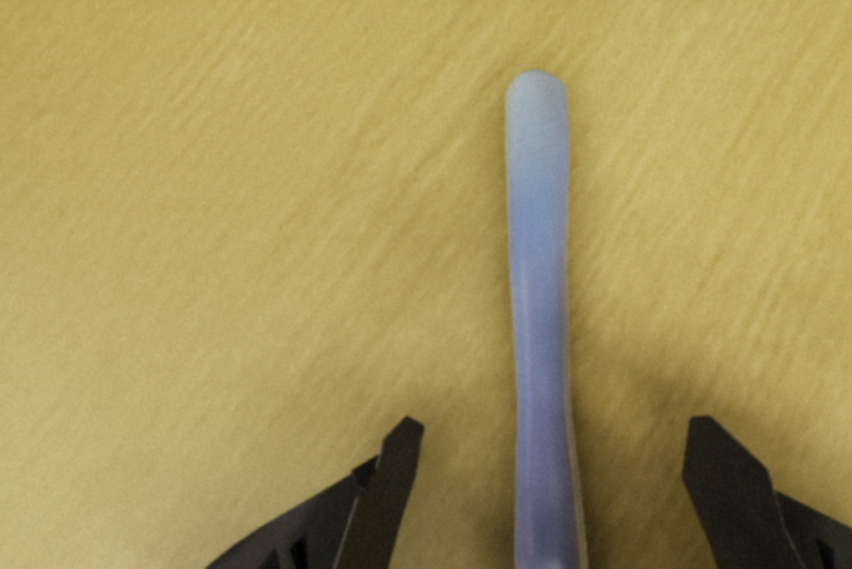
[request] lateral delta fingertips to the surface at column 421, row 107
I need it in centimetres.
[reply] left by 2.3
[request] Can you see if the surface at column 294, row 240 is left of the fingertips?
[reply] yes
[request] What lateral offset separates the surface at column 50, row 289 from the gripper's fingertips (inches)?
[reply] left by 4.2
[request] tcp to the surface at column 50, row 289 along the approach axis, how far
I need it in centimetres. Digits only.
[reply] 5.3
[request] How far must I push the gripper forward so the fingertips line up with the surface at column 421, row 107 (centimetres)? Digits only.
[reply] 8.6
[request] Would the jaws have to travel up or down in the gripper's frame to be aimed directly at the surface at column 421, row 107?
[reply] up
